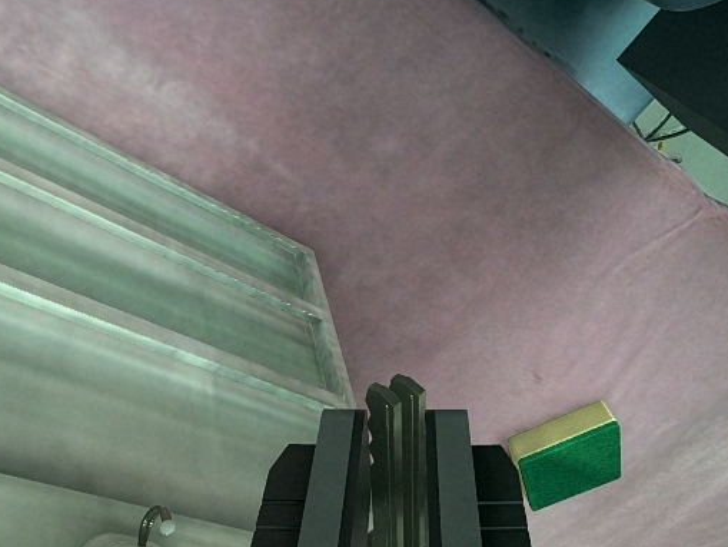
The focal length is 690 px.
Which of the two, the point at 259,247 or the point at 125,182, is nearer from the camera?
the point at 125,182

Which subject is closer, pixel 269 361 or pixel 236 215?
pixel 269 361

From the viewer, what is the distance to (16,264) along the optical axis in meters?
0.238

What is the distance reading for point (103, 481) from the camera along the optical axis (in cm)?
19.4

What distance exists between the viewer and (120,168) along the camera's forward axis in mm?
334

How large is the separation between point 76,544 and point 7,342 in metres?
0.068

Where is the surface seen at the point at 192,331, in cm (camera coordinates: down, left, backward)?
(2.2, 6.6, -27.1)

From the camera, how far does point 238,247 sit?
0.349 metres

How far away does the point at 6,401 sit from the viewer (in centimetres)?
19.4

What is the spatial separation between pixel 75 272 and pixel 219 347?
0.191ft

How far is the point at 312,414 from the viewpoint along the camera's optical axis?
0.915ft

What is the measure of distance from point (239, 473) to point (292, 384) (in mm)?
53

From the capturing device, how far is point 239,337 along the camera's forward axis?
0.946ft

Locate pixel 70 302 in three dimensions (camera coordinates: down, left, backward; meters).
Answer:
(0.009, 0.095, -0.232)

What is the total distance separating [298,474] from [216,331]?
0.186m

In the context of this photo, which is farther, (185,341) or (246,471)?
(185,341)

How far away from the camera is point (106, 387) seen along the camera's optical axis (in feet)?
0.725

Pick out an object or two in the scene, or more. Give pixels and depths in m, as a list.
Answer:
- green sponge [568,470]: 0.523 m
